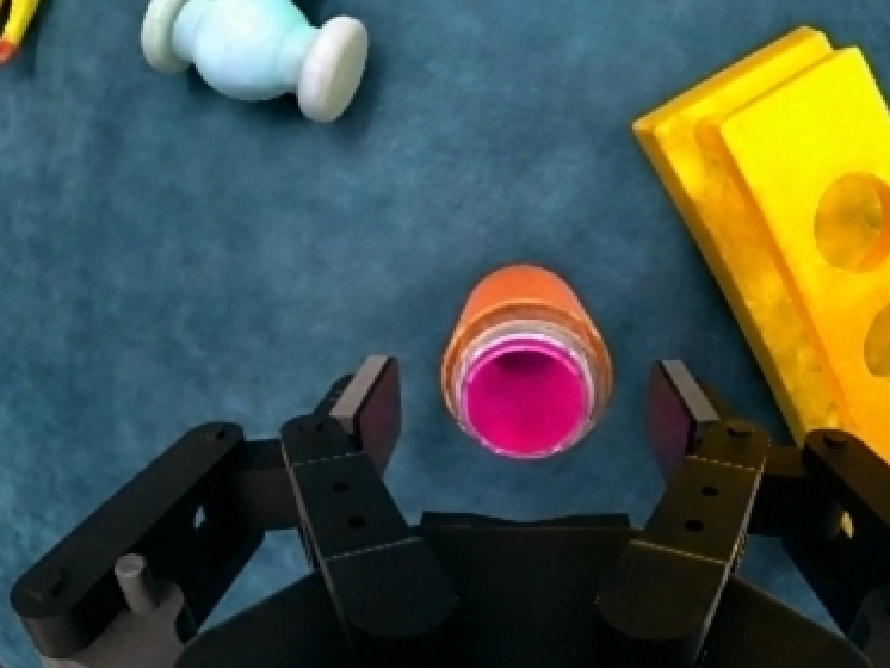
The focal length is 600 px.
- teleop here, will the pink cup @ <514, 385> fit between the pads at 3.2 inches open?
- yes
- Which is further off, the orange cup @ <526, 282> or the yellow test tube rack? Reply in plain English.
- Of the orange cup @ <526, 282> and the yellow test tube rack, the more distant from the viewpoint is the orange cup.
